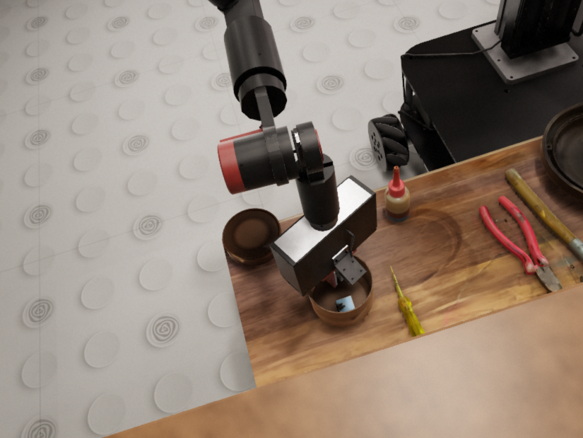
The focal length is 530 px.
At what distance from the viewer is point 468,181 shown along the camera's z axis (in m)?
0.899

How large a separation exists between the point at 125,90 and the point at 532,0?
1312mm

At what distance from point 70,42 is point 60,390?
1356 millimetres

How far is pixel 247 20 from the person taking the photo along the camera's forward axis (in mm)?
608

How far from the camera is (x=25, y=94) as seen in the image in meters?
1.920

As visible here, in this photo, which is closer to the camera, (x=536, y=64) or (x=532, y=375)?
(x=532, y=375)

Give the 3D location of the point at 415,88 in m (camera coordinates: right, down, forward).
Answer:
(0.289, -0.304, 1.234)

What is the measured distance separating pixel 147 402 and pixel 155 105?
0.980m

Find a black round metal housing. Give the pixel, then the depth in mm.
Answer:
[569,147], 873 mm

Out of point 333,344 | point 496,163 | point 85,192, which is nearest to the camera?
point 333,344

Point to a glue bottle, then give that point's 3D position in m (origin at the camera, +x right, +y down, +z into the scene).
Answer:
[393,212], at (0.163, -0.010, 0.853)

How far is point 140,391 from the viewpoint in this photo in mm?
1271

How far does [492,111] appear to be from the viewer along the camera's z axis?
45.83 inches

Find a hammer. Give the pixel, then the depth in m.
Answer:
[582,253], 0.784 m

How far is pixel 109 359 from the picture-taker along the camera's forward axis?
1.327 metres

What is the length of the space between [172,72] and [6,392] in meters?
1.128

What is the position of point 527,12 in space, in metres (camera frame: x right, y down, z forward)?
(0.482, -0.421, 1.086)

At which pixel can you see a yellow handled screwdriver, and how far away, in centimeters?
(413,323), 76.5 centimeters

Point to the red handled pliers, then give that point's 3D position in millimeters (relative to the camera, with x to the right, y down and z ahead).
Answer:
(540, 269), at (367, 75, 785)

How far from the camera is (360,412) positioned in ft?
1.260

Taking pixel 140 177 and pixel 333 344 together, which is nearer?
pixel 333 344

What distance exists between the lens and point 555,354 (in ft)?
1.264
